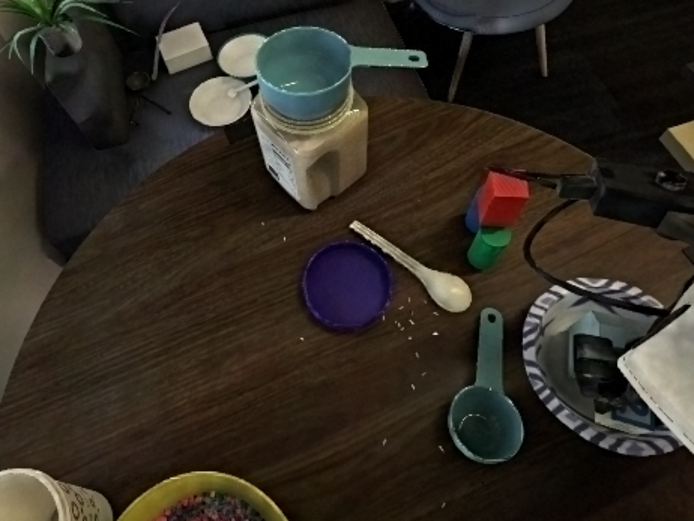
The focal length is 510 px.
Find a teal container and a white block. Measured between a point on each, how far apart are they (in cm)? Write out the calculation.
Teal container: at (307, 87), depth: about 52.0 cm
White block: at (185, 47), depth: about 156.2 cm
Difference in the image plane: about 46.4 cm
Depth difference = 156.2 - 52.0 = 104.2 cm
Total distance = sqrt(difference in the image plane^2 + depth difference^2) = sqrt(46.4^2 + 104.2^2) = 114.1 cm
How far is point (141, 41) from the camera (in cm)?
165.0
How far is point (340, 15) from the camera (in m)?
1.65
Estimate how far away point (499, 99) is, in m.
1.96
